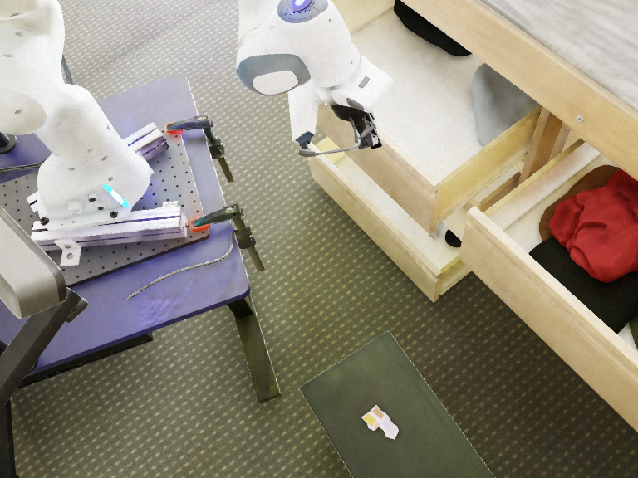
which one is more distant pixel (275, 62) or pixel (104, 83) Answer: pixel (104, 83)
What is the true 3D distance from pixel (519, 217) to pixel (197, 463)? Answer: roughly 111 centimeters
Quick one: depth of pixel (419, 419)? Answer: roughly 122 centimeters
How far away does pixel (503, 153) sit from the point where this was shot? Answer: roughly 129 centimeters
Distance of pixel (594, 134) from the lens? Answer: roughly 103 centimeters
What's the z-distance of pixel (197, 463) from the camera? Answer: roughly 169 centimeters
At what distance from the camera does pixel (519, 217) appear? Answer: roughly 130 centimeters
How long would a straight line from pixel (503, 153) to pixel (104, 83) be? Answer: roughly 178 centimeters
